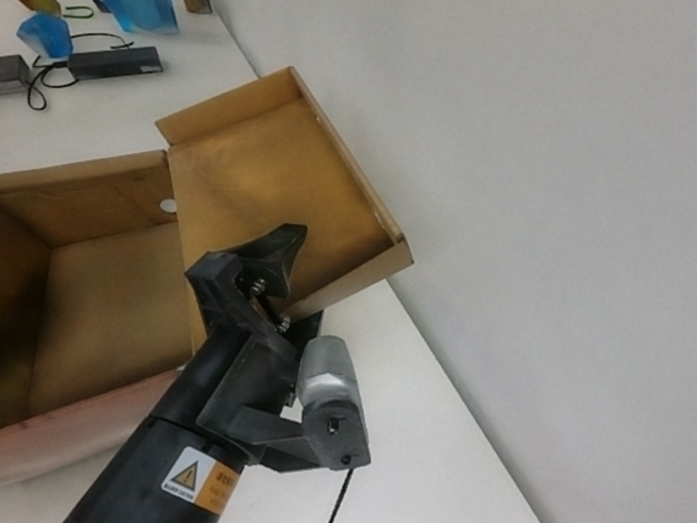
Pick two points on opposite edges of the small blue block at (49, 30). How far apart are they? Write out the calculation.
Actual size ≈ 10.9 cm
Edge pixels: (38, 54), (56, 17)
Size in the image = √((56 - 38)² + (54 - 17)²) = 41 px
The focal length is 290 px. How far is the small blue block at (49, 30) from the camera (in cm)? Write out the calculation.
Depth = focal length × actual size / size in the image = 290 × 10.9 / 41 = 77.1 cm
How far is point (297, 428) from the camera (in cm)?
12.8
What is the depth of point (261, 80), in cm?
38.1
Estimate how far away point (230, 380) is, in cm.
14.3
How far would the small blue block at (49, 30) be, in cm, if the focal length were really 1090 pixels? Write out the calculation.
Depth = focal length × actual size / size in the image = 1090 × 10.9 / 41 = 289.8 cm
